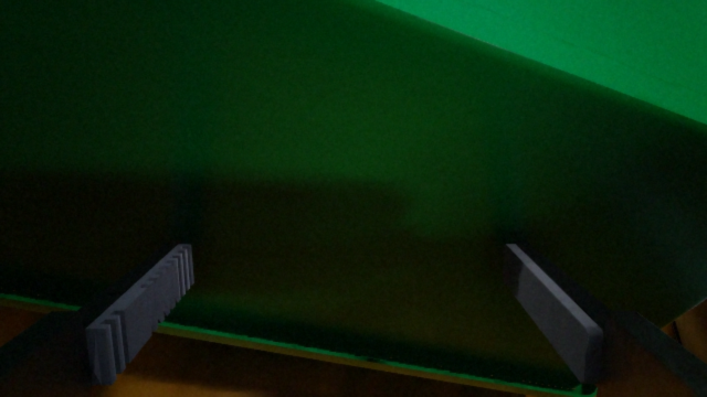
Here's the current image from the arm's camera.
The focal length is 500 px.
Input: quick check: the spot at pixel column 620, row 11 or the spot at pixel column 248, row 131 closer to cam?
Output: the spot at pixel column 248, row 131
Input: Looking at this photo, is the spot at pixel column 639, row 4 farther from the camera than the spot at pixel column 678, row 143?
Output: yes
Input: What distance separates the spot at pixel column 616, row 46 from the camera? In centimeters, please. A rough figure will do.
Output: around 13 cm
